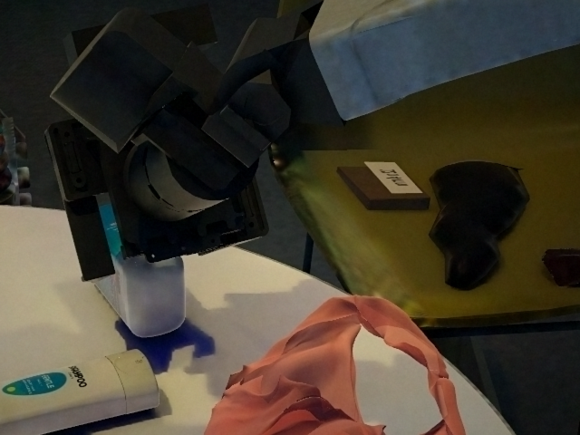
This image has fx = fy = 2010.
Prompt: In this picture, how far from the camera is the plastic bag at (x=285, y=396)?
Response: About 1.01 meters.

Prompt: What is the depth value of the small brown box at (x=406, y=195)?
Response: About 2.27 meters.

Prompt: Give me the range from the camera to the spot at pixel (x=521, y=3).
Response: About 1.08 meters.

